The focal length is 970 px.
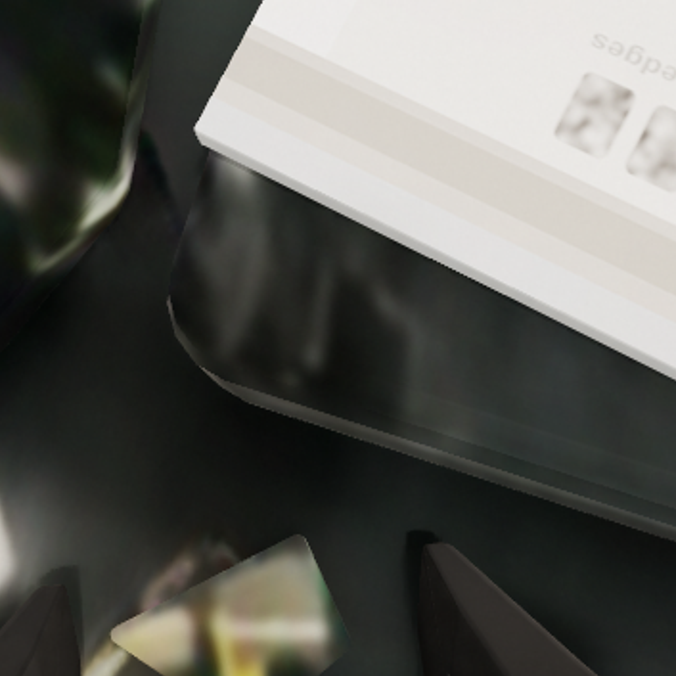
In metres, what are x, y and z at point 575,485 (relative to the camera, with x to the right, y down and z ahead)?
(0.025, 0.016, 0.105)

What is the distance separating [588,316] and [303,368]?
0.098ft

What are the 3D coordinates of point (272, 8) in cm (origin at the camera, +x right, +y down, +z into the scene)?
(-0.7, -3.5, 10.7)

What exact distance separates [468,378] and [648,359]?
0.059 feet

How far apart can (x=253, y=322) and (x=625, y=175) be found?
0.136 ft

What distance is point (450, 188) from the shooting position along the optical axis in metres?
0.103

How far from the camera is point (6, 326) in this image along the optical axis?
11.8cm

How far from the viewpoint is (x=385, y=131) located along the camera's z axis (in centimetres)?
10.4

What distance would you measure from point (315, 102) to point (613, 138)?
3.1cm

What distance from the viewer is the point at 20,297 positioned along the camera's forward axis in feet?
0.381

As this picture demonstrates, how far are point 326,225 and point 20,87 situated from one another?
1.70 inches

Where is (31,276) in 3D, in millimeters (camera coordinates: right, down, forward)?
(-37, -7, 115)

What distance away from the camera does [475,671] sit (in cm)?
8.7

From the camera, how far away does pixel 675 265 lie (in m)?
0.101

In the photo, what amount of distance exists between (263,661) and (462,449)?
0.111ft

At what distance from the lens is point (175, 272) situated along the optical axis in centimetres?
10.9

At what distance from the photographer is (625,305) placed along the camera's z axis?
10.1 centimetres

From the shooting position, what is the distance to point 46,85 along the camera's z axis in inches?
4.70
